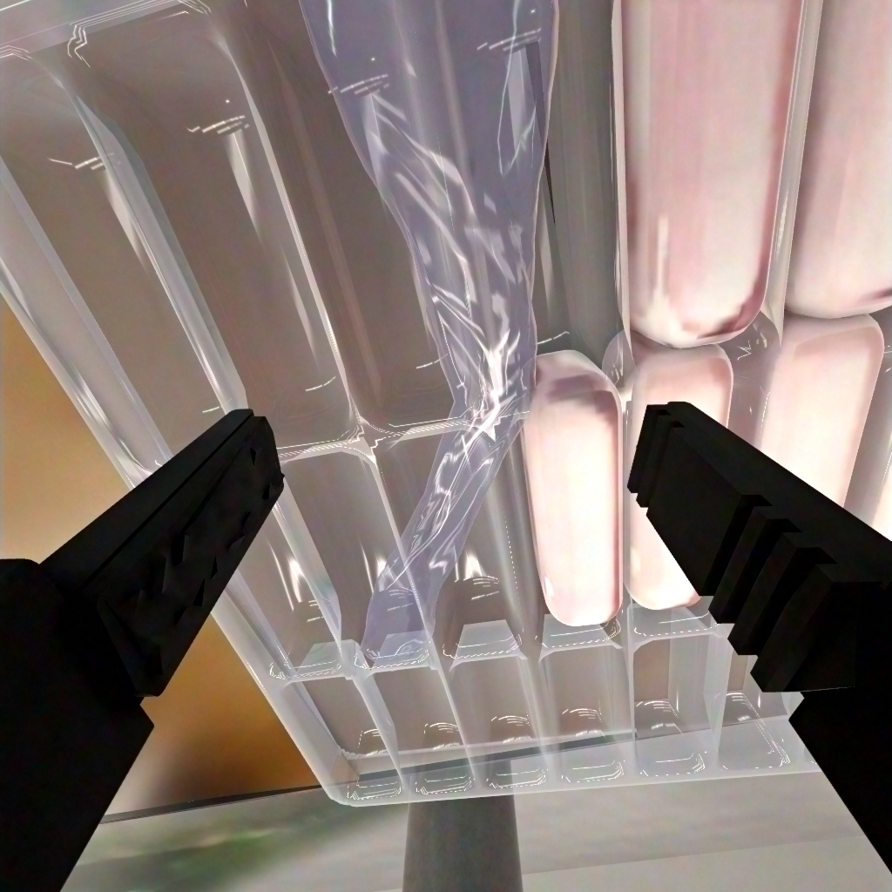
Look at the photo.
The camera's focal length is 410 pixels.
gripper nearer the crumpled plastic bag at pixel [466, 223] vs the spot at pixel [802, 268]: The crumpled plastic bag
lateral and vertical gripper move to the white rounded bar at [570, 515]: 0.04 metres right, 0.05 metres down
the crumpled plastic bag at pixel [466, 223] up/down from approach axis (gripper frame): 0.03 metres up
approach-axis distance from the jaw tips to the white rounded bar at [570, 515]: 0.05 metres
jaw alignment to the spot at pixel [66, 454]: 0.16 metres left, 0.05 metres down
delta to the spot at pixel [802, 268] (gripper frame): 0.09 metres right, 0.02 metres up, 0.06 metres forward
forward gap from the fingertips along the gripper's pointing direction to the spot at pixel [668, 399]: 0.05 metres
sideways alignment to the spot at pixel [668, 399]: 0.06 metres right
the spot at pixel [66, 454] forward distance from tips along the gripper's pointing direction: 0.09 metres
